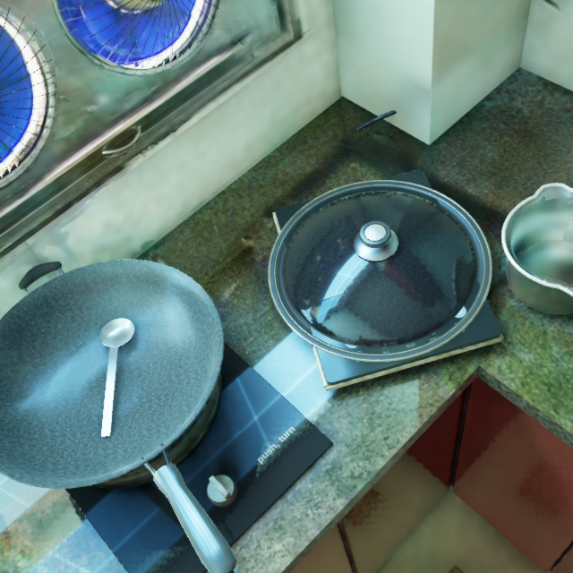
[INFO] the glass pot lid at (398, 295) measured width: 14 inches.
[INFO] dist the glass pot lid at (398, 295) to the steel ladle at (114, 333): 18 inches.
